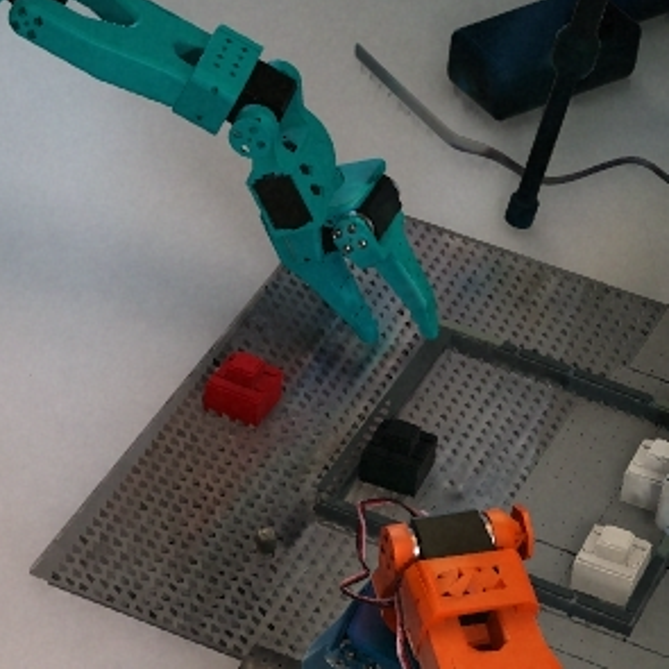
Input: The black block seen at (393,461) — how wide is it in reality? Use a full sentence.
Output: From the image, the width of the black block seen at (393,461) is estimated at 0.04 meters.
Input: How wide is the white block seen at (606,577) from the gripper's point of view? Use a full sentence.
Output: Side to side, the width of the white block seen at (606,577) is about 0.03 meters.
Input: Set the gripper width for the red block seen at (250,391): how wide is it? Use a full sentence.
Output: To fit around the red block seen at (250,391), the fingers should spread 0.04 meters.
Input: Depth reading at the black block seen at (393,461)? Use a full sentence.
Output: The depth of the black block seen at (393,461) is 1.95 meters.
